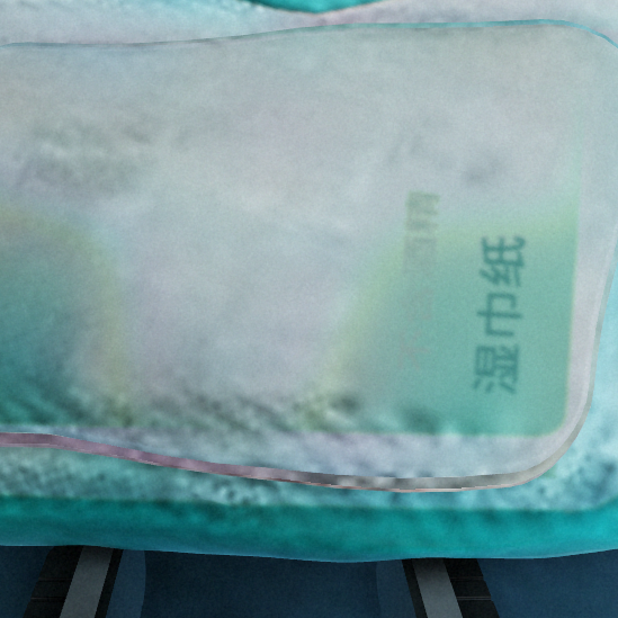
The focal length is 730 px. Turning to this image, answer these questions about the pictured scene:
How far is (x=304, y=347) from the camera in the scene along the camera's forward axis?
9.9 centimetres

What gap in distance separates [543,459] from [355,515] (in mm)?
27

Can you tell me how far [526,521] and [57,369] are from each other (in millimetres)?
69

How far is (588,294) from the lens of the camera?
10.2 centimetres

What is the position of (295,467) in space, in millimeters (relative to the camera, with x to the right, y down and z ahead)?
(-2, 21, 98)

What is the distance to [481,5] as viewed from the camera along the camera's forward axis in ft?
0.354

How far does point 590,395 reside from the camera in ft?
0.341

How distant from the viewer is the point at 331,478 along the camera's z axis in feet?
0.325

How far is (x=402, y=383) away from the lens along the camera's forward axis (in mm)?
98

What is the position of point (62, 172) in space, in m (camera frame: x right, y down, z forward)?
(-0.036, -0.020, 0.103)

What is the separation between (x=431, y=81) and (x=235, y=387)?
0.050 metres

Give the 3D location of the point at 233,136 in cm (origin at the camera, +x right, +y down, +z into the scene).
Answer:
(-1.1, -2.5, 10.3)

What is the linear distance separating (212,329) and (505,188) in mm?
45

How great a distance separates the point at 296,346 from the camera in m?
0.099

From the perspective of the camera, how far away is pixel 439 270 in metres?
0.100

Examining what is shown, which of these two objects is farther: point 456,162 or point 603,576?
point 603,576

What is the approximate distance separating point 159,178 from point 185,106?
1.1cm

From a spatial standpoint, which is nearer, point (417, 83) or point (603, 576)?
point (417, 83)

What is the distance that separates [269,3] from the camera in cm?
11.4

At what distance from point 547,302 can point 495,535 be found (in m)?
0.033
